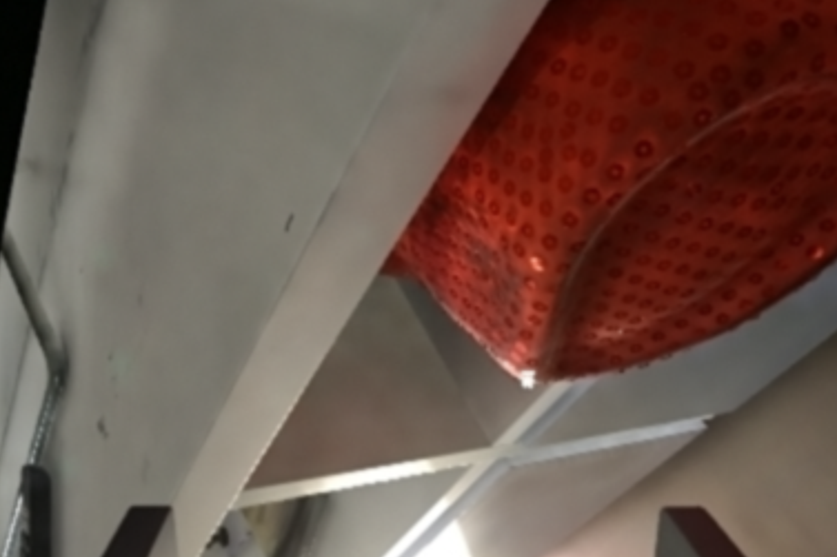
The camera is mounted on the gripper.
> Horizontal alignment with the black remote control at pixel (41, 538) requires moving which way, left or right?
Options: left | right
left
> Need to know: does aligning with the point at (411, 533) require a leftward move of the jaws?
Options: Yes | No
No
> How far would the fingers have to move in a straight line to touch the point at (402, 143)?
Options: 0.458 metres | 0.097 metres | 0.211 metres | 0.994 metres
0.097 metres
